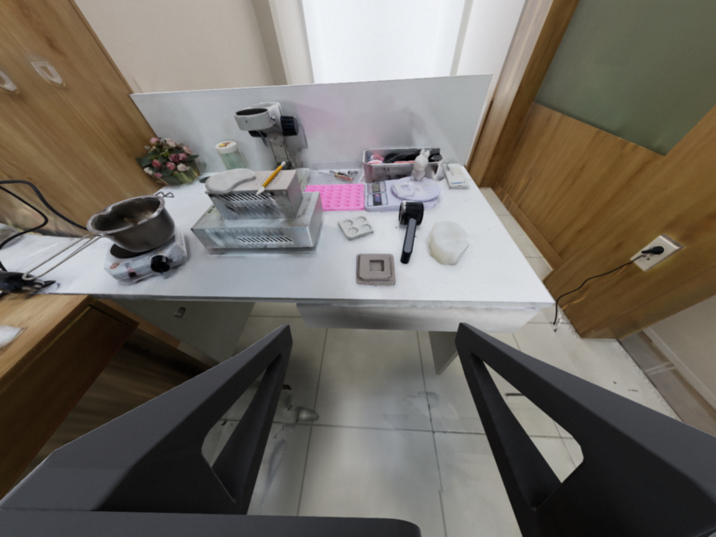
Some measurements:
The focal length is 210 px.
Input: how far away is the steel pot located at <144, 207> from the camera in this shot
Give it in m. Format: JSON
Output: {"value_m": 0.458}
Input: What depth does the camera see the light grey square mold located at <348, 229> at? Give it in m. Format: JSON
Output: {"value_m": 0.522}
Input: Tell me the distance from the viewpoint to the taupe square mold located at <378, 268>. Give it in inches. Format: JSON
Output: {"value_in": 17.0}
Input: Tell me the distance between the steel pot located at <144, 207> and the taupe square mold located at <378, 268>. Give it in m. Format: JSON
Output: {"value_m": 0.530}
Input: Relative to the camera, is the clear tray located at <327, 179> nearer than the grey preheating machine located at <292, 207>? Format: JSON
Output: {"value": false}
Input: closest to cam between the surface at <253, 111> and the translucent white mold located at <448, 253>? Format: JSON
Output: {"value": "translucent white mold located at <448, 253>"}
